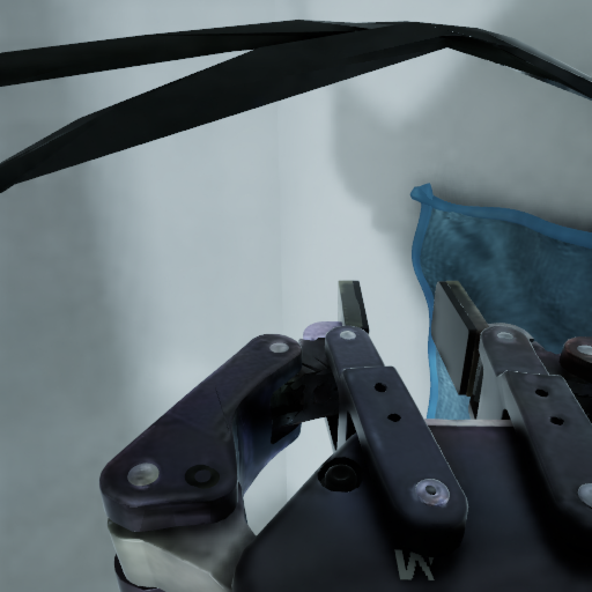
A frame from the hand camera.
Question: What depth would a depth sensor at the camera report for the point at x=265, y=393?
Answer: about 11.0cm

Question: Please compare the point at x=191, y=444 and the point at x=473, y=209 and say which is nearer to the camera.
Answer: the point at x=191, y=444

Question: Which one is deeper in the image, the point at x=446, y=589 or the point at x=165, y=445?
Answer: the point at x=165, y=445

Question: What is the Euclidean distance between the point at x=371, y=450 and the point at x=165, y=445?
Answer: about 3.8cm

Question: How far is the point at x=446, y=589 located from the point at x=488, y=235?
Answer: about 13.5cm

